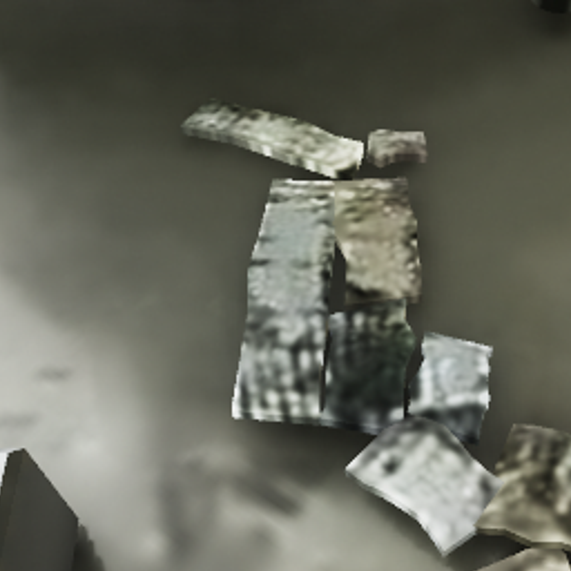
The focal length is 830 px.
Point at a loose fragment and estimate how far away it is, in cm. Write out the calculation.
Pixel: (429, 467)
Edges: (377, 436), (479, 519)
Span in pixels = sqrt((479 - 377)**2 + (519 - 436)**2) = 132 px
Physical span ~ 2.7 cm
Depth = focal length * physical span / span in pixels = 830 * 2.7 / 132 = 17.0 cm
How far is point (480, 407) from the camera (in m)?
0.17
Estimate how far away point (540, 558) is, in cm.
15.5
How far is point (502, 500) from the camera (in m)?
0.16
